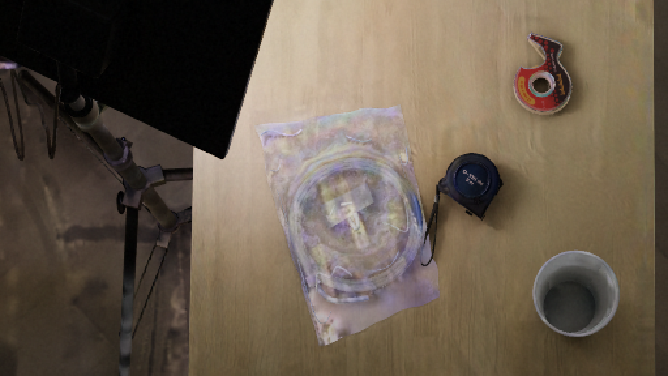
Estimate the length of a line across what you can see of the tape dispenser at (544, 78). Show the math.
Real span ≈ 8.4 cm
Edges: (533, 113), (557, 41)
Span in pixels = √((557 - 533)² + (113 - 41)²) = 76 px
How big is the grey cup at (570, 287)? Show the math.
Real span ≈ 9.0 cm
Edges: (545, 262), (606, 323)
Span in pixels = √((606 - 545)² + (323 - 262)²) = 86 px
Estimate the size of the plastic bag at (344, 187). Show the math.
Real span ≈ 23.9 cm
Edges: (327, 115), (376, 322)
Span in pixels = √((376 - 327)² + (322 - 115)²) = 213 px
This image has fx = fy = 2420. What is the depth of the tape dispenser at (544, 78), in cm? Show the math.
Depth = focal length · real span / span in pixels = 2420 · 8.4 / 76 = 267.5 cm
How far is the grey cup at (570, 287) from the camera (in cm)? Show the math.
Depth = focal length · real span / span in pixels = 2420 · 9.0 / 86 = 253.3 cm
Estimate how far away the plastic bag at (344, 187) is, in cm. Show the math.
Depth = focal length · real span / span in pixels = 2420 · 23.9 / 213 = 271.5 cm
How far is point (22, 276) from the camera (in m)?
3.383
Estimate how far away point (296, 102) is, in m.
2.714
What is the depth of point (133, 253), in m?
3.065
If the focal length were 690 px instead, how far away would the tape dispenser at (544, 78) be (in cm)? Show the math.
Depth = focal length · real span / span in pixels = 690 · 8.4 / 76 = 76.3 cm
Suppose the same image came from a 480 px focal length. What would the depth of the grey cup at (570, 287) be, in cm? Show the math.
Depth = focal length · real span / span in pixels = 480 · 9.0 / 86 = 50.2 cm
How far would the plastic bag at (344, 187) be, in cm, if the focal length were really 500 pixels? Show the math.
Depth = focal length · real span / span in pixels = 500 · 23.9 / 213 = 56.1 cm
